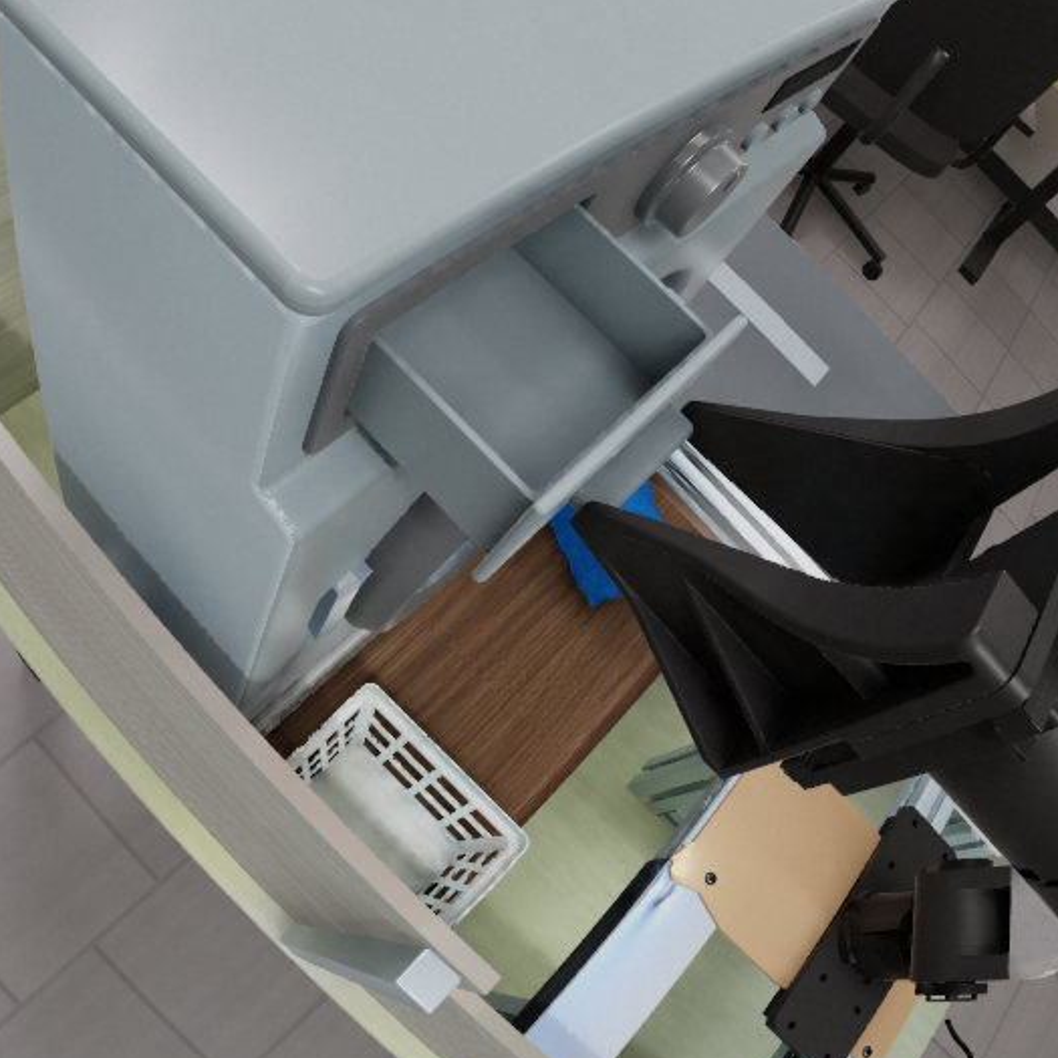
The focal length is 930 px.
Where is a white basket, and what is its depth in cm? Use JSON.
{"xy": [351, 795], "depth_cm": 60.7}
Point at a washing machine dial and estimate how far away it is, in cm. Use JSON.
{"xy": [704, 160], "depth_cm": 30.3}
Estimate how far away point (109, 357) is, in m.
0.29
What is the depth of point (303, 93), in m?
0.21
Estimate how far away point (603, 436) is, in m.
0.24
